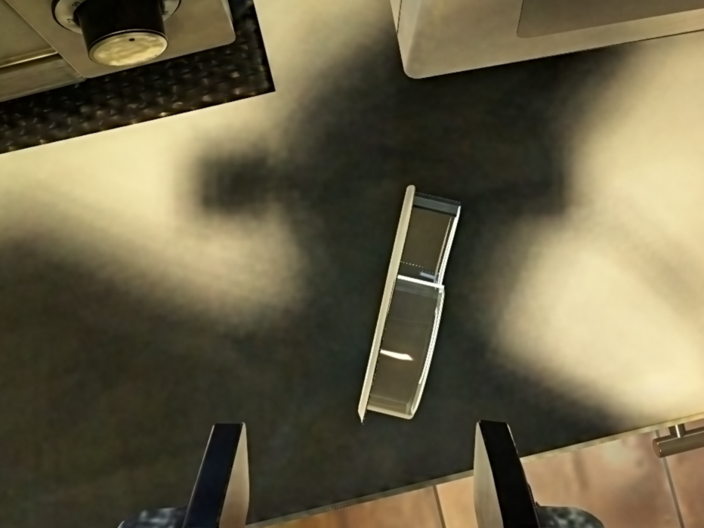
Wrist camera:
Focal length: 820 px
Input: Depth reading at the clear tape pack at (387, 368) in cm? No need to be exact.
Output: approx. 32 cm
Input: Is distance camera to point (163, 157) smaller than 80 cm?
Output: yes
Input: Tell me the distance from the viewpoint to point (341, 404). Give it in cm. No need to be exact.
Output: approx. 37 cm
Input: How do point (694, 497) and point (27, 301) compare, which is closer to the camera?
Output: point (27, 301)
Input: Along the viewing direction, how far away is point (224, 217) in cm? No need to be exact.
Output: approx. 38 cm
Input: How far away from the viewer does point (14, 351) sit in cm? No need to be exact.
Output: approx. 38 cm
